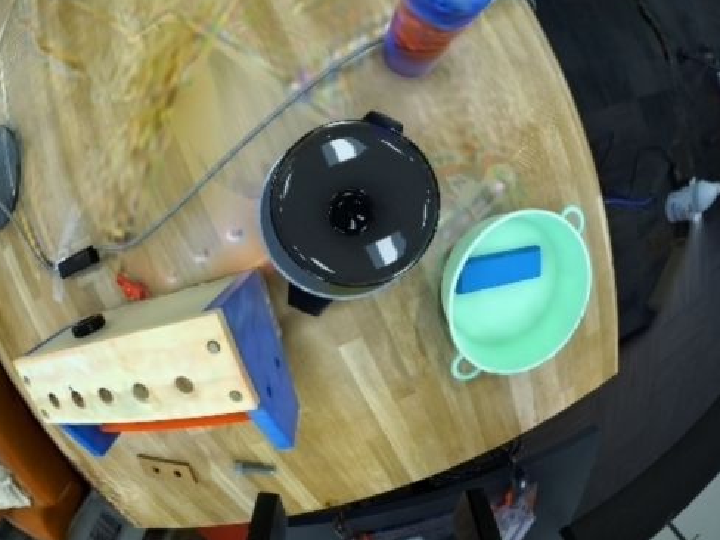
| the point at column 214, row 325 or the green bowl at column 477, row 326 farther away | The green bowl at column 477, row 326 |
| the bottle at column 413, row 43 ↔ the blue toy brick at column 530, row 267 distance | 0.229 metres |
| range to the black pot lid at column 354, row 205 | 0.196 metres |
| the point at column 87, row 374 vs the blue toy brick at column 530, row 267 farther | The blue toy brick at column 530, row 267 |
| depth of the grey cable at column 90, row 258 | 0.261 metres |
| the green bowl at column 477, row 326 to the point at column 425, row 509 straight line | 0.296 metres |
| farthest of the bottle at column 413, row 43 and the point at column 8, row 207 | The point at column 8, row 207 |
